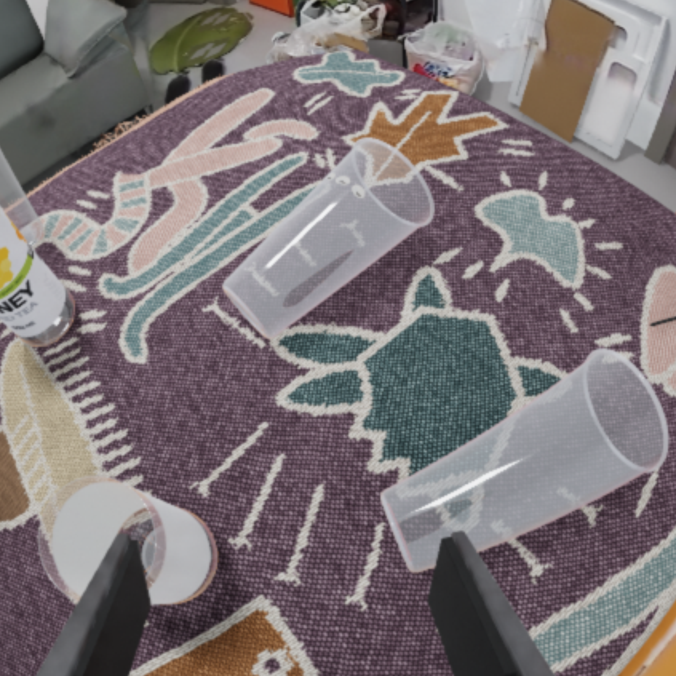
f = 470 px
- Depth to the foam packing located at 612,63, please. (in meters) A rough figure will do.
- 1.13 meters
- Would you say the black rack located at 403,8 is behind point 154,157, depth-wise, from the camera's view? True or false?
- true
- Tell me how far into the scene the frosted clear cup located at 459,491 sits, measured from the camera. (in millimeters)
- 214 millimeters
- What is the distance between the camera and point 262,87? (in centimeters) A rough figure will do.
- 48 centimeters
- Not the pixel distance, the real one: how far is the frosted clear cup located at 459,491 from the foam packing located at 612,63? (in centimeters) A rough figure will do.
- 152 centimeters
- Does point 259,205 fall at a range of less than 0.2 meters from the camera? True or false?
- false
